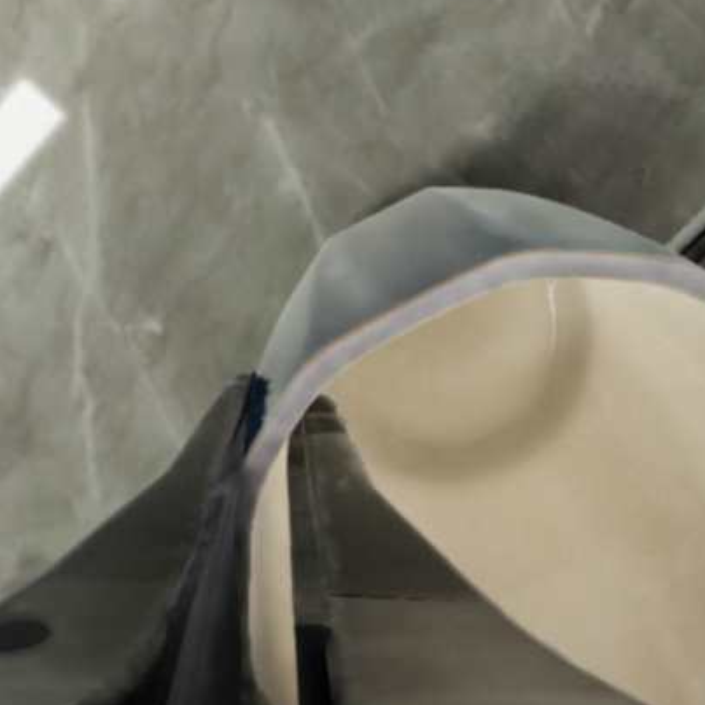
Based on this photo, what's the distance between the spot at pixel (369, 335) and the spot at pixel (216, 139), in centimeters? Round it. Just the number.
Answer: 12
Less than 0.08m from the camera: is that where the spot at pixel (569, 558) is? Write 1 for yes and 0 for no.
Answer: 0
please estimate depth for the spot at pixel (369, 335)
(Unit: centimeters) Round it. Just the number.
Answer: 11
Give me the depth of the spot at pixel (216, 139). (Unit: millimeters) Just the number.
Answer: 210
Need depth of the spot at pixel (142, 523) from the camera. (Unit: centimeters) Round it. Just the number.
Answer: 9
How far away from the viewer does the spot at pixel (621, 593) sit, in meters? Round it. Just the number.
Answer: 0.17
